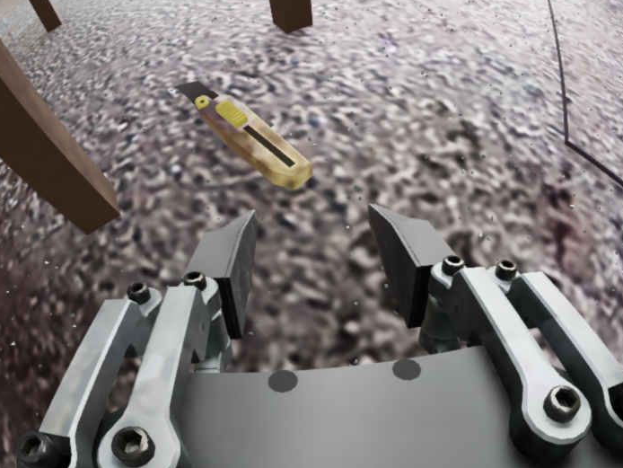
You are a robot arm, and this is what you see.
1. gripper to the thin dark wire near x=591, y=158: go left or go right?
right
2. Forward distance along the gripper's pointing direction, fingertips to the thin dark wire near x=591, y=158? (in cm) Number only.
5.7
3. Relative to the gripper's current aim, how far over and up or down is the yellow utility knife near x=290, y=162? (in cm) Number only. Positive means right and down.
(-0.9, -0.6)
